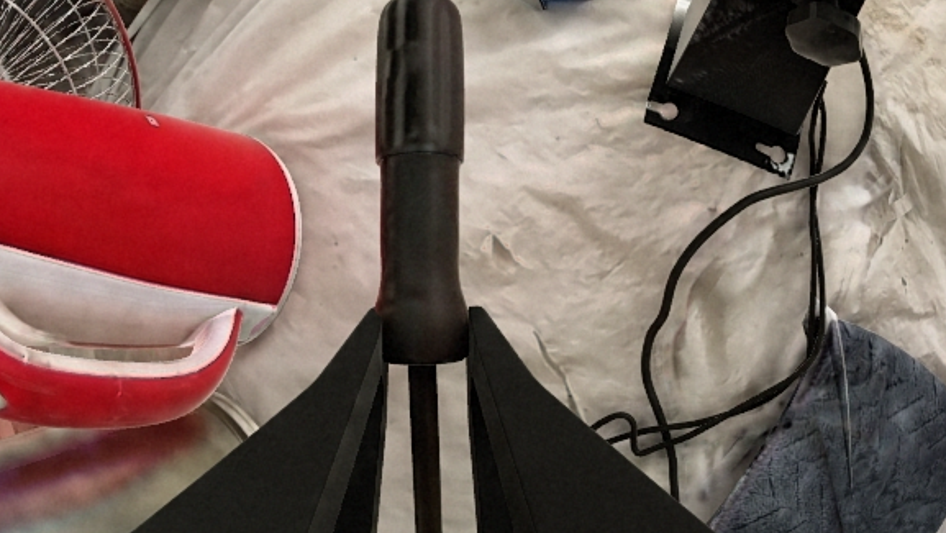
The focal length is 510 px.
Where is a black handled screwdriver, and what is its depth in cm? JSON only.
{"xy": [412, 215], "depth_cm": 10.1}
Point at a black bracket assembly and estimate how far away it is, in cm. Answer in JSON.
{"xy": [727, 38], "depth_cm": 19.7}
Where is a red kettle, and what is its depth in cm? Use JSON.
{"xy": [131, 217], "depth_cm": 23.1}
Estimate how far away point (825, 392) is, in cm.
19.8
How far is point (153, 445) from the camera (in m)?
0.27
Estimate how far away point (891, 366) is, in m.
0.18
